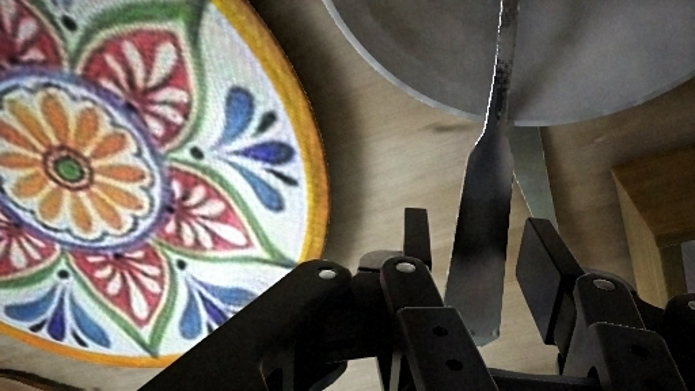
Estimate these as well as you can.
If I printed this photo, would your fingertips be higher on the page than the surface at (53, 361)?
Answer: yes
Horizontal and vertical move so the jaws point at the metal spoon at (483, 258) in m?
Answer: 0.006 m to the right, 0.011 m down
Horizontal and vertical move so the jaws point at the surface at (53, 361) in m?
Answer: 0.252 m to the left, 0.163 m down
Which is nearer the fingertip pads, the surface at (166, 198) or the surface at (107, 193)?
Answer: the surface at (166, 198)
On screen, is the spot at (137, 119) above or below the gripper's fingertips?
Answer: above
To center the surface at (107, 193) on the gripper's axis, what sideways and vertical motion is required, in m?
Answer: 0.170 m to the left, 0.022 m down
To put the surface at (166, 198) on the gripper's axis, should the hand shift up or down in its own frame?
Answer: down
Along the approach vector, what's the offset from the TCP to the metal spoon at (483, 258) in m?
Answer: 0.007 m
